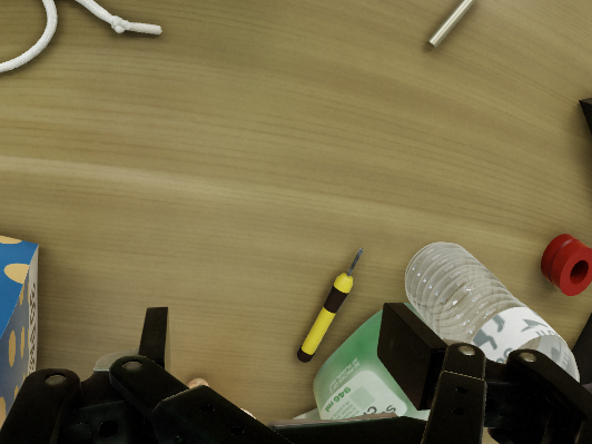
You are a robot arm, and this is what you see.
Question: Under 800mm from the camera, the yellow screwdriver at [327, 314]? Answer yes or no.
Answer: Yes.

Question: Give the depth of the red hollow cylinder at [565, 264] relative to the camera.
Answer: 385mm.

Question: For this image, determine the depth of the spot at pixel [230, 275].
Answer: 353mm.

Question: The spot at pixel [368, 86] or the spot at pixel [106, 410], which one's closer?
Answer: The spot at pixel [106, 410].

